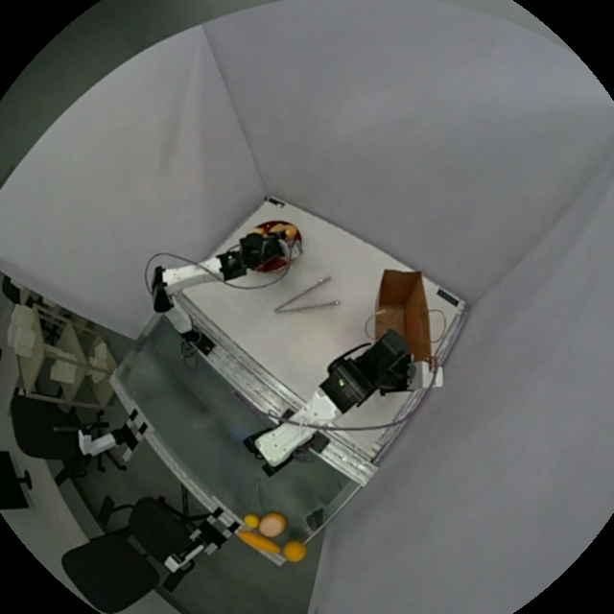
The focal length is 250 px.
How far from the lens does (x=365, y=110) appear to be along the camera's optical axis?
567mm

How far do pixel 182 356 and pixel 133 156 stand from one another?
847mm

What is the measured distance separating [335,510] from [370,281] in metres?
0.93

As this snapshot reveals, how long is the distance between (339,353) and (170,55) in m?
1.30

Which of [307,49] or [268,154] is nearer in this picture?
[307,49]

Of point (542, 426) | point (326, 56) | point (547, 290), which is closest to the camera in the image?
point (542, 426)

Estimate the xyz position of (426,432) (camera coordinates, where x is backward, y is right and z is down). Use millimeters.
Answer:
(-621, 346, 363)

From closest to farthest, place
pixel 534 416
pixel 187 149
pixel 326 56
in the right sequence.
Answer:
pixel 534 416 < pixel 326 56 < pixel 187 149

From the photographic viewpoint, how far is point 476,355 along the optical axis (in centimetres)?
62.2

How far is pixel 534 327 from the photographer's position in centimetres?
36.4

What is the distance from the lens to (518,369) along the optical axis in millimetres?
354

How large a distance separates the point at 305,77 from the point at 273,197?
836mm

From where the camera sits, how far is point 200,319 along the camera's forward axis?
3.693ft

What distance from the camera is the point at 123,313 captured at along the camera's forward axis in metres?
0.98

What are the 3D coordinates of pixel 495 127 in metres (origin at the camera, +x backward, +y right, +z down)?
(-0.362, 0.429, -0.409)

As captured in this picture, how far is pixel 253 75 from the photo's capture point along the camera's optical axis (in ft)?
2.07

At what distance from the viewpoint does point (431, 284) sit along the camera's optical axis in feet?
3.28

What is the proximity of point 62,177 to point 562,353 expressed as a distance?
128.7 centimetres

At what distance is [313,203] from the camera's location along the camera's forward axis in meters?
1.18

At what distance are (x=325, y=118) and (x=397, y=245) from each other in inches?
23.48

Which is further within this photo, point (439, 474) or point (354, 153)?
point (354, 153)

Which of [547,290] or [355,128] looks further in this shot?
[355,128]

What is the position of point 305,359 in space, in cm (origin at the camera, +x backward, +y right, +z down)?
(-96.5, -0.6, 20.1)
